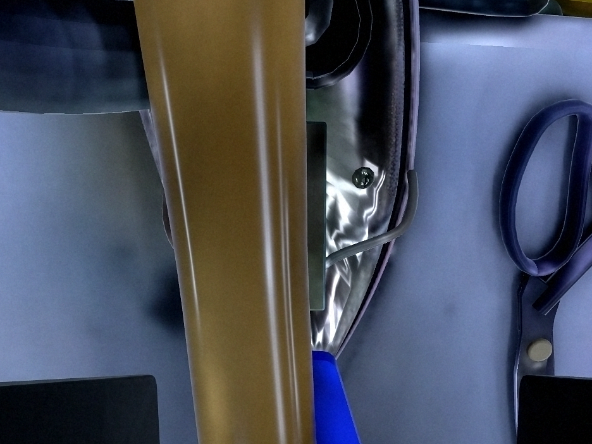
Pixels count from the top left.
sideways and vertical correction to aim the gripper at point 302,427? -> You point straight at point 302,427 after moving 8 mm left and 24 mm down.
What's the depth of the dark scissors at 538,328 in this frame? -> The dark scissors lie at roughly 249 mm from the camera.
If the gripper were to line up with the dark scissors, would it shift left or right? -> Horizontally, the dark scissors are offset from the gripper to the right.
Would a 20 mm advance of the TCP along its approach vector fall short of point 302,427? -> Yes
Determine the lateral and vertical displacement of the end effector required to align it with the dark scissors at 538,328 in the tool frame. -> To center the dark scissors at 538,328 on the tool axis, the gripper moves 99 mm right and 42 mm down.
